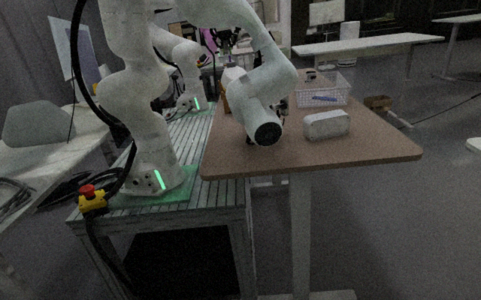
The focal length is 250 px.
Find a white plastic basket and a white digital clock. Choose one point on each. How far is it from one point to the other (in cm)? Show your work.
White plastic basket: pixel (341, 85), depth ≈ 110.9 cm
White digital clock: pixel (332, 121), depth ≈ 75.7 cm
Difference across the image ≈ 25.9 cm
Depth difference = 110.9 − 75.7 = 35.2 cm
Distance = √(difference across the image² + depth difference²) = √(25.9² + 35.2²) = 43.7 cm
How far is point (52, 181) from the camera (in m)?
0.852
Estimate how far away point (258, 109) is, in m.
0.581
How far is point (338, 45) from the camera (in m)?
2.384
